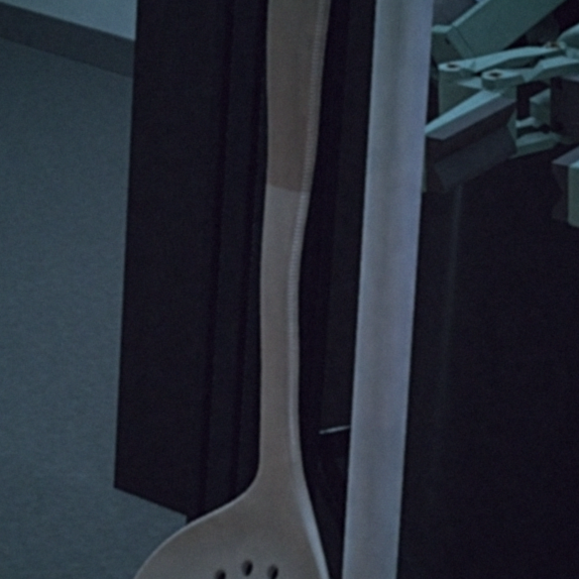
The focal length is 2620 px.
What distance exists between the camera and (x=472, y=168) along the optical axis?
970mm

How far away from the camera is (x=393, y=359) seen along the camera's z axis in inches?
35.29

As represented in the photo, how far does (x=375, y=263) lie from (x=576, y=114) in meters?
0.154

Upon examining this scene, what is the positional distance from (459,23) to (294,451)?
55.6 centimetres

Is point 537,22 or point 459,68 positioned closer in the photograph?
point 459,68

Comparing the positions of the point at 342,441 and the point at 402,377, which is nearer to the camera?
the point at 402,377

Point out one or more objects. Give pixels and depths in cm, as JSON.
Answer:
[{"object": "white utensil stand", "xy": [400, 197], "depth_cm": 87.9}, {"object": "brown slotted skimmer spoon", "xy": [266, 532], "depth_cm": 89.9}]

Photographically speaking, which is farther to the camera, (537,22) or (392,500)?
(537,22)

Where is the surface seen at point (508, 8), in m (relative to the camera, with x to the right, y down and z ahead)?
(0.117, -0.150, 1.400)

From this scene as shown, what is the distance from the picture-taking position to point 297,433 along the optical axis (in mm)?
879

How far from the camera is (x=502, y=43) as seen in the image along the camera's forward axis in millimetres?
1400

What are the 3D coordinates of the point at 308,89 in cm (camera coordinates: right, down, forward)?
(0.6, -6.4, 84.0)

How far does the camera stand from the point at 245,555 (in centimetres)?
90.8

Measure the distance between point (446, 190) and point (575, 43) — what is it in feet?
0.365

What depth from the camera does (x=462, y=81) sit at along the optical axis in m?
1.004

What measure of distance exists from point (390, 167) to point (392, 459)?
0.343 ft

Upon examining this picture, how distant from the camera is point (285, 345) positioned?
0.866 m

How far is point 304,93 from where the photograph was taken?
84.0cm
